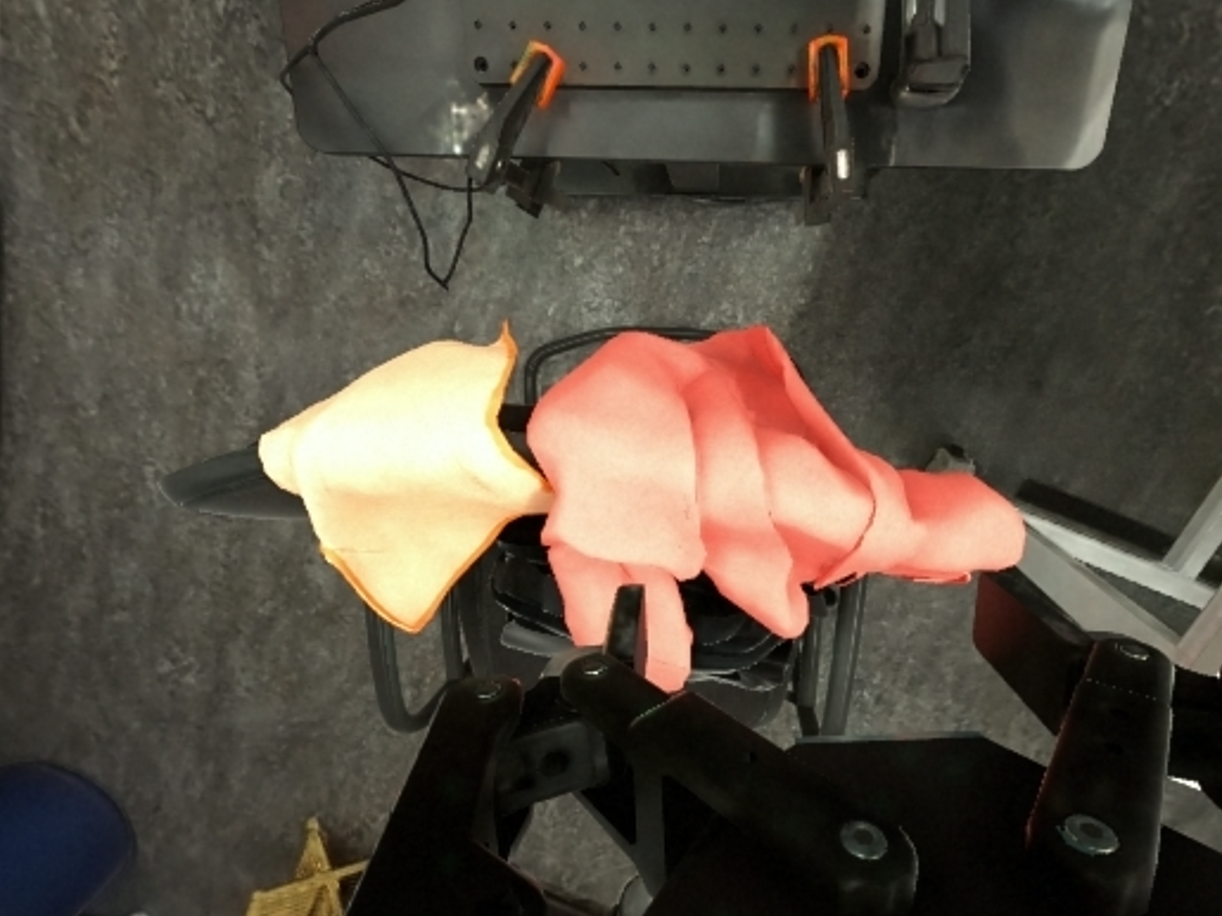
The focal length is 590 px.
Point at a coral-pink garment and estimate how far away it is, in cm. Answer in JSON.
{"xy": [767, 482], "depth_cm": 31.8}
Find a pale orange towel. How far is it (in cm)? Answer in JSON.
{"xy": [406, 509], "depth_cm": 38.9}
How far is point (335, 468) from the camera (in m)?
0.326
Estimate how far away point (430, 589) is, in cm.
41.2
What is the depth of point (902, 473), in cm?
40.3
